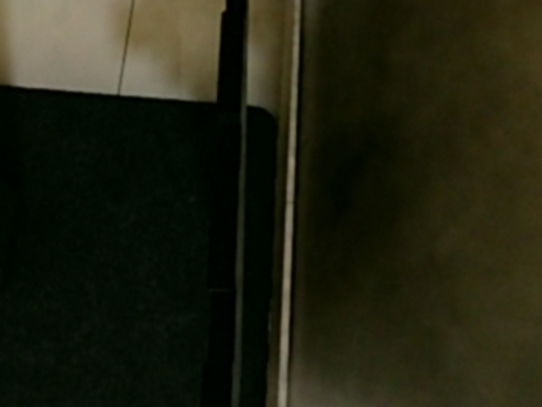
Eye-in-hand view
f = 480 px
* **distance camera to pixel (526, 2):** 0.213 m.
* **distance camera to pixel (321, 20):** 0.622 m.
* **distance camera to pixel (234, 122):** 0.165 m.
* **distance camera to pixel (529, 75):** 0.207 m.
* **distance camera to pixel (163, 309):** 0.721 m.
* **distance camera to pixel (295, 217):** 0.675 m.
